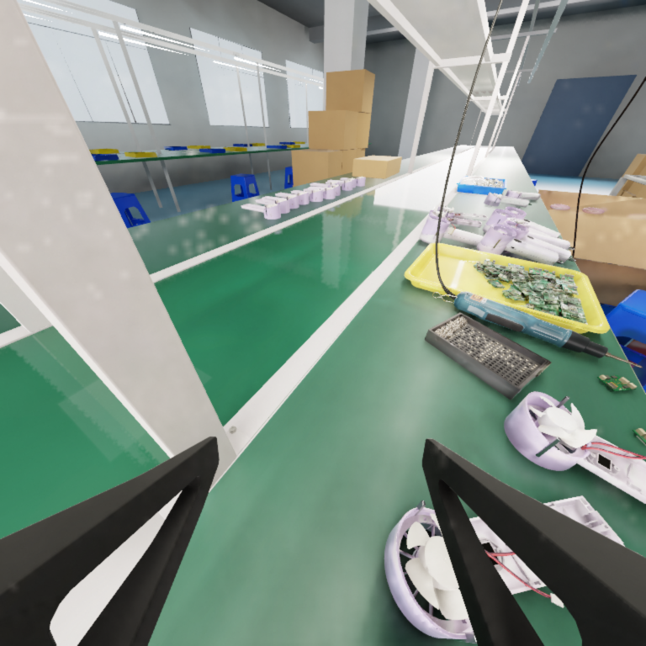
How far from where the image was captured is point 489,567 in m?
0.07

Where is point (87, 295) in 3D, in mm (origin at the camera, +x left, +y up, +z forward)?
(100, 12, 102)

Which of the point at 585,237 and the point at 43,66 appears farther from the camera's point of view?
the point at 585,237

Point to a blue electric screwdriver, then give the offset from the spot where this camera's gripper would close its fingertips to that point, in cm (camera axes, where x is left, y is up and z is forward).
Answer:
(486, 312), offset (-28.1, 7.3, 30.7)

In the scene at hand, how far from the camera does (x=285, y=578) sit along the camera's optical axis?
0.18 meters

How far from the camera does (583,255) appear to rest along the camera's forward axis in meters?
1.13

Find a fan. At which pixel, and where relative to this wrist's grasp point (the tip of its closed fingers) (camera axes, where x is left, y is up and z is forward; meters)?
(503,235), offset (-0.457, 0.277, 0.503)

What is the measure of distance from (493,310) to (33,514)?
2.009 feet

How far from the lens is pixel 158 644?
0.16m

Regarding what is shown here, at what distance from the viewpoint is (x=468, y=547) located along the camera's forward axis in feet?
0.25

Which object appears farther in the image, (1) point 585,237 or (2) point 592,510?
(1) point 585,237

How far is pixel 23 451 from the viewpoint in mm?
256

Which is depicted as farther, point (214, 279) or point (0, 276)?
point (214, 279)

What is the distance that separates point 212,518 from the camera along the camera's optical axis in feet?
0.69

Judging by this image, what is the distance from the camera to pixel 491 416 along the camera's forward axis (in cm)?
28.9

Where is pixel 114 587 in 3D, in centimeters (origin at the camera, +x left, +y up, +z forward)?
(15.4, -19.6, 17.8)

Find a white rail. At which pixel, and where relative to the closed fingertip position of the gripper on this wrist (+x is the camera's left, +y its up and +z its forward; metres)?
(280, 379), offset (0.057, -0.023, 0.224)

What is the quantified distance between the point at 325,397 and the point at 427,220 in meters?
0.63

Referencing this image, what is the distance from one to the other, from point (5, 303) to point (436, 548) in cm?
62.1

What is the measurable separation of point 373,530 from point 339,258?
56.8 centimetres

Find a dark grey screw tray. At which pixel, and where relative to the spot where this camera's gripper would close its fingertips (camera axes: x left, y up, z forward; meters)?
(489,357), offset (-0.241, 0.005, 0.243)
